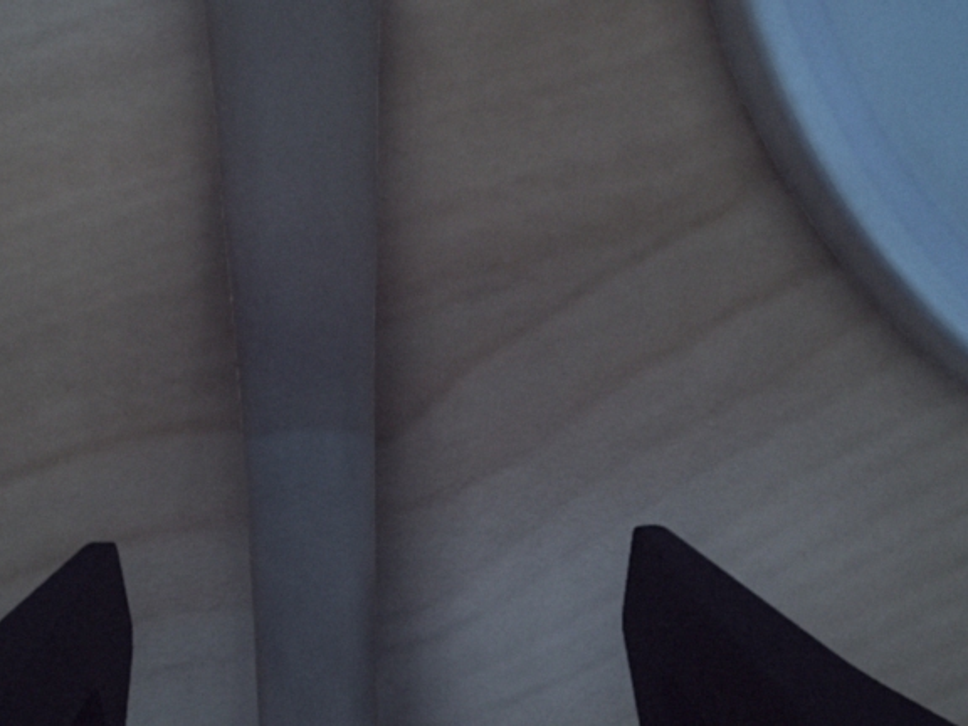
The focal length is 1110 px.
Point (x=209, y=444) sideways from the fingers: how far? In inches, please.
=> 0.9 left
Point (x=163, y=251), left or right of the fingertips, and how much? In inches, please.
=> 1.1 left
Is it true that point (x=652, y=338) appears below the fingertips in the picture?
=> no
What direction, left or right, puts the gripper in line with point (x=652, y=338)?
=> right
